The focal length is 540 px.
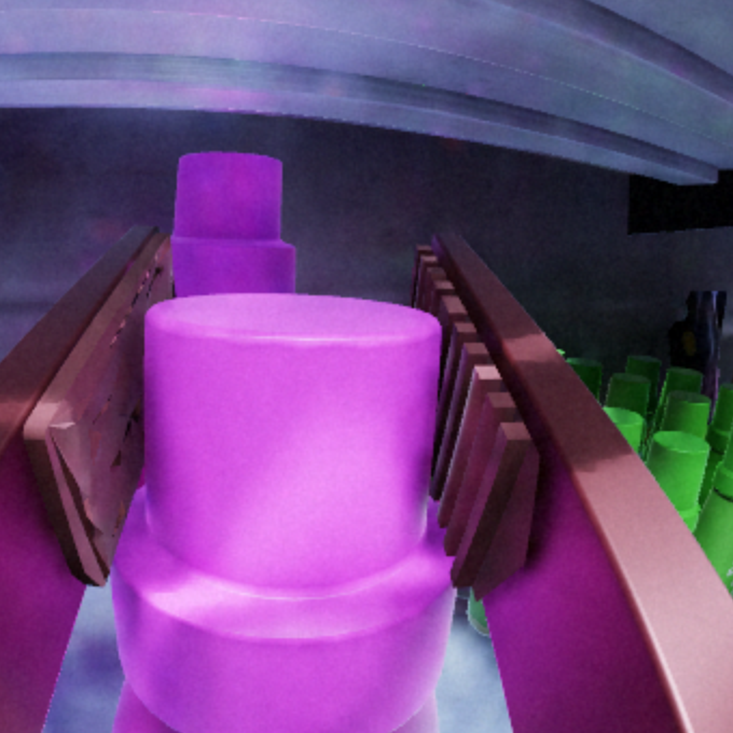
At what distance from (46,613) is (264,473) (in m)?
0.02

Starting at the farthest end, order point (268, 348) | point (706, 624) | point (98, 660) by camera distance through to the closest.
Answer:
point (98, 660) → point (268, 348) → point (706, 624)

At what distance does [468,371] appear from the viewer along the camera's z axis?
0.166 ft

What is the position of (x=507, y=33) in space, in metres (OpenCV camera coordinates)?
(0.044, -0.095, 0.132)

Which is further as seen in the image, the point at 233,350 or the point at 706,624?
the point at 233,350

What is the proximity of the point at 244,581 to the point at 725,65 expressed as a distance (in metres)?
0.23

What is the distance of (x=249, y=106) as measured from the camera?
0.773 feet

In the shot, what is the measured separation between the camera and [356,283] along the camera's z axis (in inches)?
14.26

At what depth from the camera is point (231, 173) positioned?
174 millimetres

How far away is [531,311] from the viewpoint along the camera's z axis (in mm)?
426

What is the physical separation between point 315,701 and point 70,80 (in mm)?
230

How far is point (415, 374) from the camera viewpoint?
0.169 feet

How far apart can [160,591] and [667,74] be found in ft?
0.65

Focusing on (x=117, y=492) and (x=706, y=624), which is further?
(x=117, y=492)

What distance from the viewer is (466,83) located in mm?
226

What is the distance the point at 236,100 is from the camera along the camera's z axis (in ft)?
0.73

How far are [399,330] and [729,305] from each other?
675mm

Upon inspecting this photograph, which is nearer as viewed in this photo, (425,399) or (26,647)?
(26,647)

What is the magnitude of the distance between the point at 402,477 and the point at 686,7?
16.2cm

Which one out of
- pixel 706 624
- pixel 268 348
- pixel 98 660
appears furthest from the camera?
pixel 98 660

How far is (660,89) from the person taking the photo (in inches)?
6.32

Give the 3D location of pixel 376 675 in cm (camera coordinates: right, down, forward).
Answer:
(0.2, 3.2, 5.0)

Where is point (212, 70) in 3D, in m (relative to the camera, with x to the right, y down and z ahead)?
(-0.063, -0.125, 0.196)
